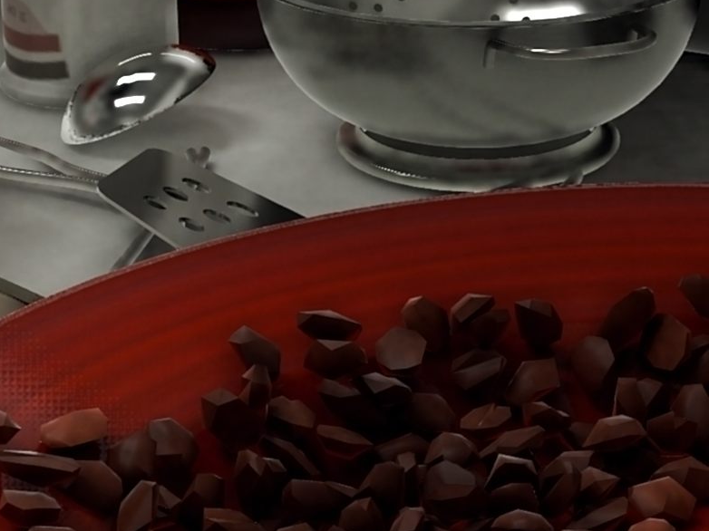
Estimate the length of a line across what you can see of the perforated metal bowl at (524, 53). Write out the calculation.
Actual size ≈ 8.2 cm
Edge pixels: (270, 43), (687, 43)
Apparent size = 687 − 270 = 417 px
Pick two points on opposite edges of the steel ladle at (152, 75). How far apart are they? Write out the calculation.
Actual size ≈ 3.3 cm
Edge pixels: (62, 121), (202, 51)
Apparent size = √((202 − 62)² + (121 − 51)²) = 157 px
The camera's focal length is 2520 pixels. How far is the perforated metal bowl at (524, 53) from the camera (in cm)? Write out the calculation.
Depth = focal length × actual size ÷ apparent size = 2520 × 8.2 ÷ 417 = 49.6 cm
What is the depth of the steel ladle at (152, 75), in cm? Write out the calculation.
Depth = focal length × actual size ÷ apparent size = 2520 × 3.3 ÷ 157 = 53.0 cm
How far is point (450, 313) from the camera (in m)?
0.406
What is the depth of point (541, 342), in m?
0.400
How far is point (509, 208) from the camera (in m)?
0.429
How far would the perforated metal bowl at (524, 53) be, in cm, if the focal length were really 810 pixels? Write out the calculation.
Depth = focal length × actual size ÷ apparent size = 810 × 8.2 ÷ 417 = 15.9 cm
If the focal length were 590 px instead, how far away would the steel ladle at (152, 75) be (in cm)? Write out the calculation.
Depth = focal length × actual size ÷ apparent size = 590 × 3.3 ÷ 157 = 12.4 cm
